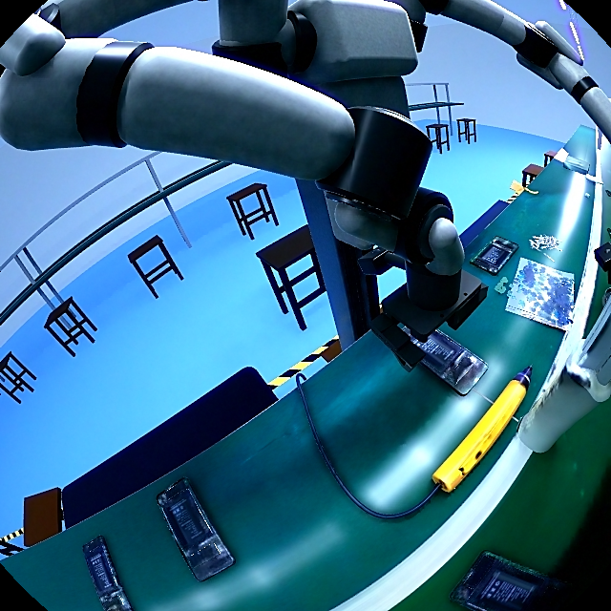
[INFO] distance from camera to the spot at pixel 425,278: 0.228m.
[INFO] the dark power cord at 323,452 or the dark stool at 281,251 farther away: The dark stool.
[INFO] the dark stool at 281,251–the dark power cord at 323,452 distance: 1.140m.
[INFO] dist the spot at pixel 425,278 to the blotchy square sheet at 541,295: 0.413m.
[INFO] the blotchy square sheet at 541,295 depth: 0.411m.
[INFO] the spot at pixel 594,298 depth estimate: 0.353m.
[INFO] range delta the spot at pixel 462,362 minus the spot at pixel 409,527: 0.137m.
